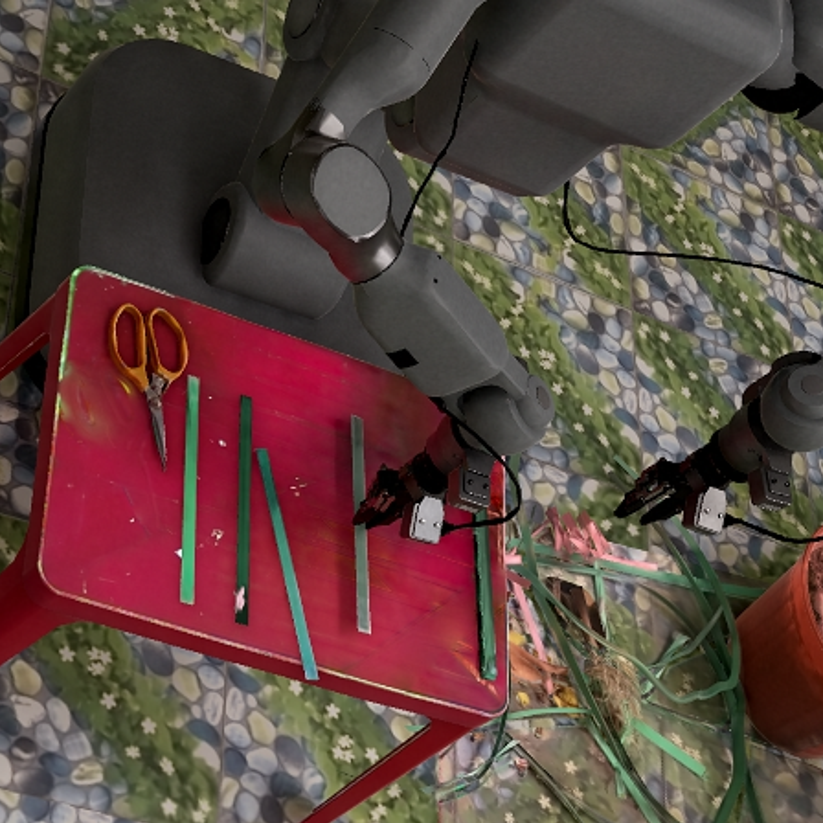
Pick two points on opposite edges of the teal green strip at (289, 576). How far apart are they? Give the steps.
Real span ≈ 29.0 cm
Opposite edges: (260, 448), (312, 679)
Apparent span = √((312 − 260)² + (679 − 448)²) = 237 px
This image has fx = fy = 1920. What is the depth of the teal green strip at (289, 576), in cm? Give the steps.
Depth = focal length × real span / apparent span = 1920 × 29.0 / 237 = 234.9 cm
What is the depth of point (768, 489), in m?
2.126
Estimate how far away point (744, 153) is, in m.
3.955
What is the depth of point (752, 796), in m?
3.126
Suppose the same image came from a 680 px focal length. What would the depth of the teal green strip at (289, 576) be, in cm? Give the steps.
Depth = focal length × real span / apparent span = 680 × 29.0 / 237 = 83.2 cm
